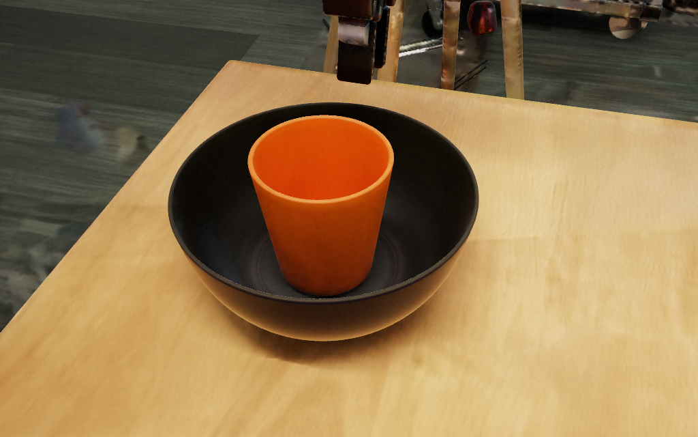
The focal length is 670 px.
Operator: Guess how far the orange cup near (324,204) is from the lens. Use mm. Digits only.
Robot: 329
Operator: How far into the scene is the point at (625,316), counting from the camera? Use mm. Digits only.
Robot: 386
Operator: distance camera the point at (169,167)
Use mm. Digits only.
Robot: 496
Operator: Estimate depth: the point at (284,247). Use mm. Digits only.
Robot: 366
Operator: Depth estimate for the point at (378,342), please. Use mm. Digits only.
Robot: 374
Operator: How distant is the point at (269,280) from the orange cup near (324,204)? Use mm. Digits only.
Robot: 94
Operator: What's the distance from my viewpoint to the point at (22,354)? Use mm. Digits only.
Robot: 371
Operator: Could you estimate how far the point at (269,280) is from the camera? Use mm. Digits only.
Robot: 403
